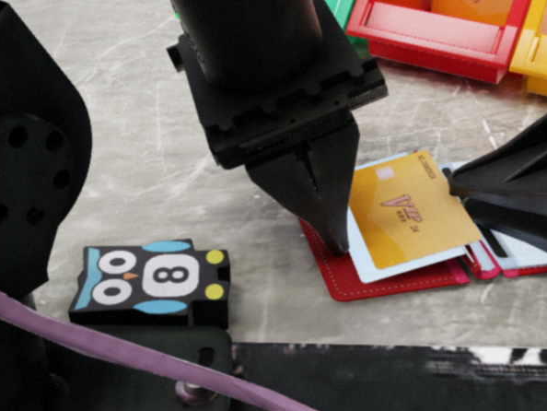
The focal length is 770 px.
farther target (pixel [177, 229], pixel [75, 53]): pixel [75, 53]
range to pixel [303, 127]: 32.6cm
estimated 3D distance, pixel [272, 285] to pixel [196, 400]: 10.2cm
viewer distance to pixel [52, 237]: 24.3cm
